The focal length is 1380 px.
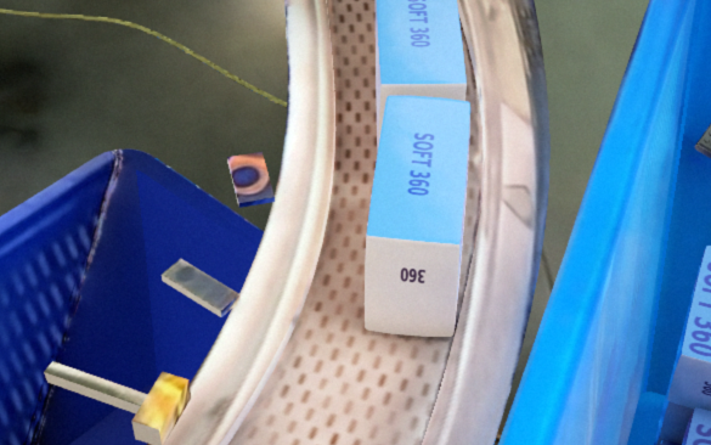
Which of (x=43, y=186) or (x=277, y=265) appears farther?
(x=43, y=186)

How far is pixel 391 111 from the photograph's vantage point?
2.861ft

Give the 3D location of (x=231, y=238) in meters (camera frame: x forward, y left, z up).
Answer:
(1.535, 0.138, -0.018)

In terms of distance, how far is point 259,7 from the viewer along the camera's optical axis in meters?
2.40

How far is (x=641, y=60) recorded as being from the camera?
92.6cm

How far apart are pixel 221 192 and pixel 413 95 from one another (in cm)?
120.7

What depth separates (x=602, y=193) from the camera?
834 millimetres

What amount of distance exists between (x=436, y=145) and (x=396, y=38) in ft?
0.35

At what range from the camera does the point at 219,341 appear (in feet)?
2.78

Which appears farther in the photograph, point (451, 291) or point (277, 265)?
point (277, 265)

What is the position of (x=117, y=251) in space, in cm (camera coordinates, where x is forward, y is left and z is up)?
(167.3, 28.8, -3.5)

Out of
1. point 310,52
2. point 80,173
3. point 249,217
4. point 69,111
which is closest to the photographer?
point 310,52

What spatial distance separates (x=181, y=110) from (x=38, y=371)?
2.202ft

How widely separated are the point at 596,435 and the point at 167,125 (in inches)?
55.05

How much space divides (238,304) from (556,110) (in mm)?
1418

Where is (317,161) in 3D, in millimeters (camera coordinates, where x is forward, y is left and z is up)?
(956, 26, 42)

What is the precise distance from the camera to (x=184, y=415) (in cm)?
80.9

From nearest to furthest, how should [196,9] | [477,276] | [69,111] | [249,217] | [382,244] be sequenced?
1. [382,244]
2. [477,276]
3. [249,217]
4. [69,111]
5. [196,9]

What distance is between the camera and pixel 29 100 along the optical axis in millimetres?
2233

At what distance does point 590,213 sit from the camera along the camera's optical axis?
82.2cm

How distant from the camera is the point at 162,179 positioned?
1.59 meters

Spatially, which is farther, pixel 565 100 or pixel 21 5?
pixel 21 5

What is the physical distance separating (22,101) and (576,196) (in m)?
0.90
